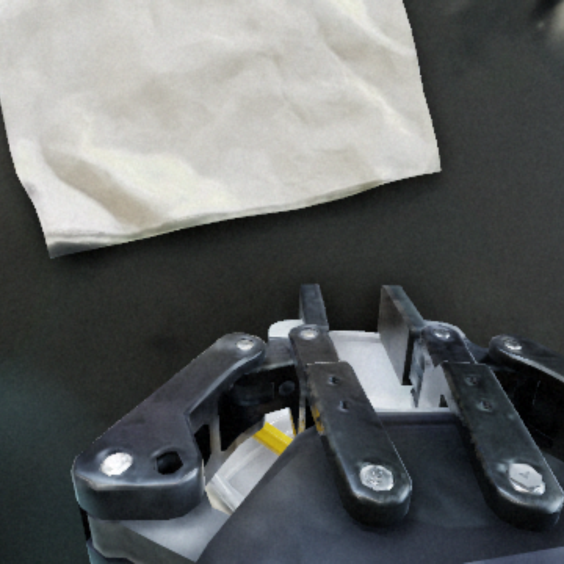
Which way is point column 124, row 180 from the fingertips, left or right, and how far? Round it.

left: 9 centimetres

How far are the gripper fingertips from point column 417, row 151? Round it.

7 centimetres

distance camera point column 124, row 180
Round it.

17 centimetres

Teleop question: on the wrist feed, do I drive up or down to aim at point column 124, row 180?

up

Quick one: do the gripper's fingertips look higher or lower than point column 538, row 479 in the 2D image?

higher

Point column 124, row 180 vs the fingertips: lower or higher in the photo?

higher

